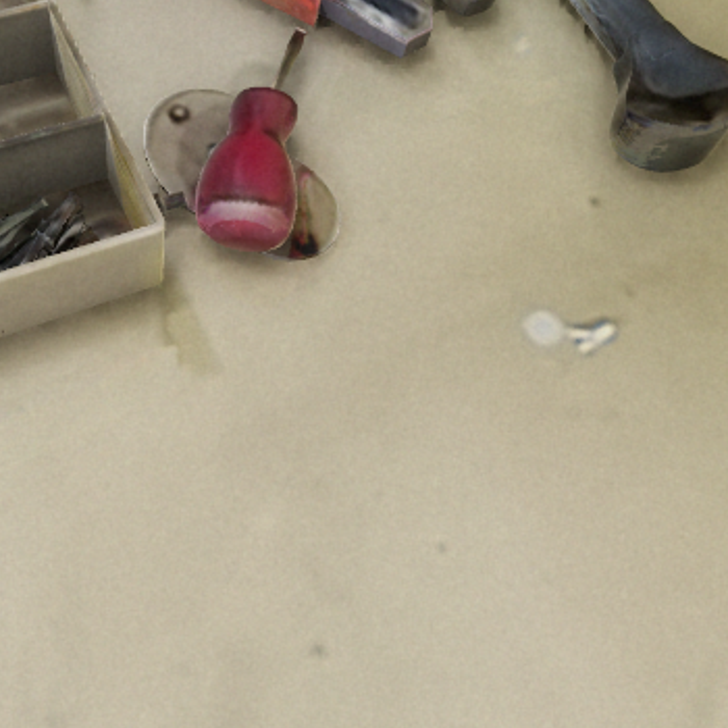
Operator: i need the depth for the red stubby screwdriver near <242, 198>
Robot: 364 millimetres
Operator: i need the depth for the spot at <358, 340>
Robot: 386 millimetres
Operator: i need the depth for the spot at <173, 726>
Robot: 336 millimetres
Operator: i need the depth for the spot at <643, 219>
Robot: 419 millimetres
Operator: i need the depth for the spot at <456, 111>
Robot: 422 millimetres
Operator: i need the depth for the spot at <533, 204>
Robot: 414 millimetres
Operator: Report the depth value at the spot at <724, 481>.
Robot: 390 millimetres
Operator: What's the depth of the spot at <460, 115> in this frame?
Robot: 422 millimetres
